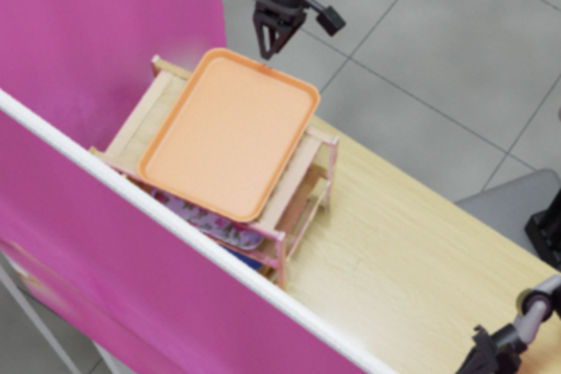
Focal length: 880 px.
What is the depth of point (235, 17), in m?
2.88
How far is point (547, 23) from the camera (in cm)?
300.0
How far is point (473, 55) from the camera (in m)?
2.92
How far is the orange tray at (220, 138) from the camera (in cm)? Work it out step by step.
Actual size ≈ 22.3 cm
Opposite edges: (174, 104), (286, 164)
Apparent size = sqrt((286 - 174)^2 + (164 - 104)^2) = 127 px
Distance = focal length * actual size / apparent size = 880 * 22.3 / 127 = 154.5 cm
